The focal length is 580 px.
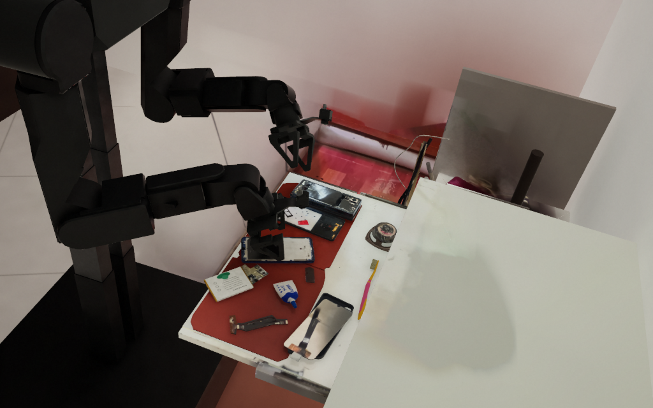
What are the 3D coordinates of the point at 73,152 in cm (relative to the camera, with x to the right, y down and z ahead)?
(-42.4, -8.6, 97.5)

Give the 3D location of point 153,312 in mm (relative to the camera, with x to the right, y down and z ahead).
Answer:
(-543, 341, 1822)

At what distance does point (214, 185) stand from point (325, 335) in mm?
363

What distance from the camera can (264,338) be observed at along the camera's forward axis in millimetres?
1126

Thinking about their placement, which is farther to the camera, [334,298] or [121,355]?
[121,355]

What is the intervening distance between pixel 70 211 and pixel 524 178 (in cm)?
126.2

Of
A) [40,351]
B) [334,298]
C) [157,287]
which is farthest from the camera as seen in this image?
[157,287]

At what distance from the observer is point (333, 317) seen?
1.172 metres

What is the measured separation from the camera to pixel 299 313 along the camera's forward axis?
3.876ft

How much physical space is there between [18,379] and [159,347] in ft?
1.238

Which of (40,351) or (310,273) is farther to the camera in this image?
(40,351)

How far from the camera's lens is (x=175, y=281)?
1929mm

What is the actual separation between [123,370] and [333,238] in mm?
774

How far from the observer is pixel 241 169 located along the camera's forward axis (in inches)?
45.01

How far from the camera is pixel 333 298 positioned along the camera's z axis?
121.9cm

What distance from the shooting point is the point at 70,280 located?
188.0 cm

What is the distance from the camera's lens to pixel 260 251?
1188 mm
